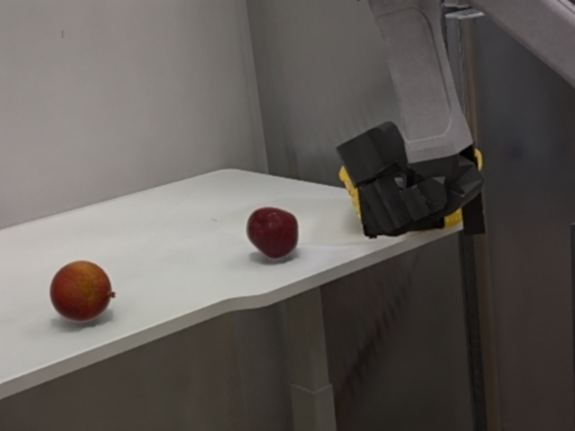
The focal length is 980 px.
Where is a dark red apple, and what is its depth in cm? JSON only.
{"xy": [266, 230], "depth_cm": 127.6}
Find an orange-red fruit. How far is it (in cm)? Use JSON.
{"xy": [82, 291], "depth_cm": 111.8}
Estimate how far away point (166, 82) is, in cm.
178.2
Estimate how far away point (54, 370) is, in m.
1.046
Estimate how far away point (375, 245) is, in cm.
133.1
